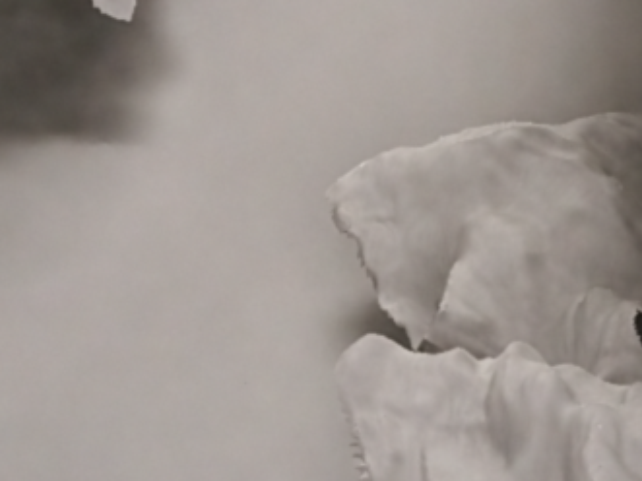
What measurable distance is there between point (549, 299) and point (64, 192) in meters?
0.09

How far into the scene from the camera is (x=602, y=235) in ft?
2.41

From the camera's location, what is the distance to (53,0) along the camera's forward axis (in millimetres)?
825

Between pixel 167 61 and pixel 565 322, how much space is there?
101mm

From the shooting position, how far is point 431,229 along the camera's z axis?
0.74m

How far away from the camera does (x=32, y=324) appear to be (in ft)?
2.55

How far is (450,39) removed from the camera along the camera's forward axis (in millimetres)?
803

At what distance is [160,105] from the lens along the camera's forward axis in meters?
0.80

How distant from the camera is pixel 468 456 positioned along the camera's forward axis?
0.70 metres

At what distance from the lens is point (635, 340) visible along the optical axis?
2.365ft

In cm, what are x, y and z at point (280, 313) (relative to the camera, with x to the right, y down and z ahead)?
(-0.5, 0.9, 76.9)

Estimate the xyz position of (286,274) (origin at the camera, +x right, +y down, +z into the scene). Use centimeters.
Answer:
(-0.4, 0.4, 77.4)

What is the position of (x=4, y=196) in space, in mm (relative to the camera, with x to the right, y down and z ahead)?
(-42, -6, 797)

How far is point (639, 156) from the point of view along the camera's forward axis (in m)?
0.75
